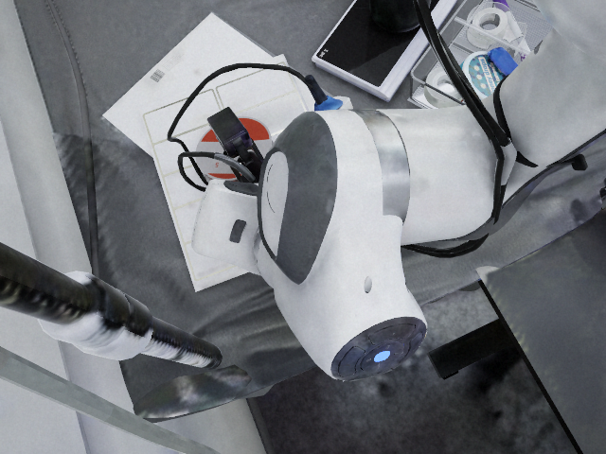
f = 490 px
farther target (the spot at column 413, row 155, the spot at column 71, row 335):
The spot at column 413, row 155
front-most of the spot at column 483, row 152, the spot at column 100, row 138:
The spot at column 483, row 152
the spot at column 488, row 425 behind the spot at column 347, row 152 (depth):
89 centimeters
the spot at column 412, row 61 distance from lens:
65 centimeters
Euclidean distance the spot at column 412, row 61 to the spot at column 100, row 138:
44 centimeters
